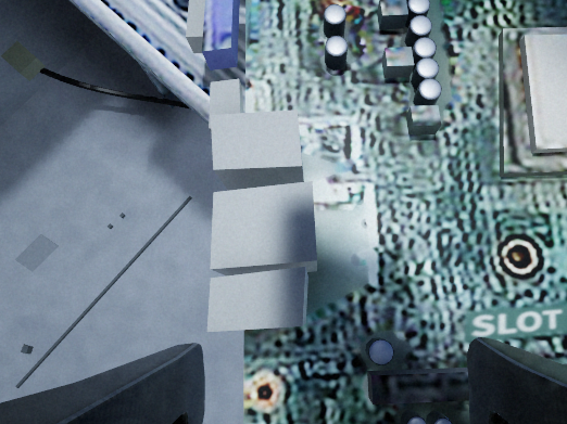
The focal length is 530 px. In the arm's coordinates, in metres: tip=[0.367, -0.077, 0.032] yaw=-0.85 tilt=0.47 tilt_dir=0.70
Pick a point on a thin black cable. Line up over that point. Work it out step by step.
Thin black cable: at (90, 87)
Going straight down, the gripper lands at: (328, 350)
Error right in the picture ≈ -0.131 m
Error up in the picture ≈ 0.137 m
Picture right, in the arm's axes = (cos(yaw), sin(yaw)) = (cos(-0.85), sin(-0.85)) = (0.660, -0.751)
Picture up, in the arm's axes = (-sin(yaw), cos(yaw)) = (0.751, 0.660)
Move = error right × picture right + error up × picture up = -0.131 × (0.660, -0.751) + 0.137 × (0.751, 0.660) = (0.016, 0.189) m
New position = tip + move = (0.367, -0.077) + (0.016, 0.189) = (0.383, 0.112) m
Length of the move = √(0.016² + 0.189²) = 0.190 m
Lined up to begin with (within 0.02 m)? 0.190 ≥ 0.02, so no
